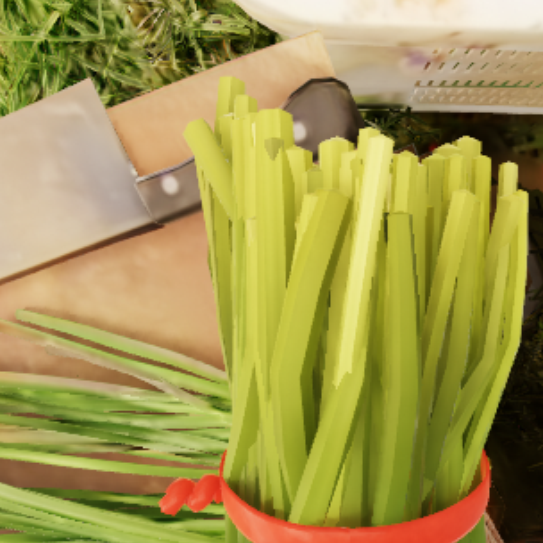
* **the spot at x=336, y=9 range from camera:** 10 inches
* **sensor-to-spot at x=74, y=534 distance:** 11 inches
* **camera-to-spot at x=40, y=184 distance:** 11 inches
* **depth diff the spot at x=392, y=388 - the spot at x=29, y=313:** -7 inches
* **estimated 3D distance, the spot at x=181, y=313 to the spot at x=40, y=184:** 4 inches
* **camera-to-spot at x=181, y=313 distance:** 11 inches
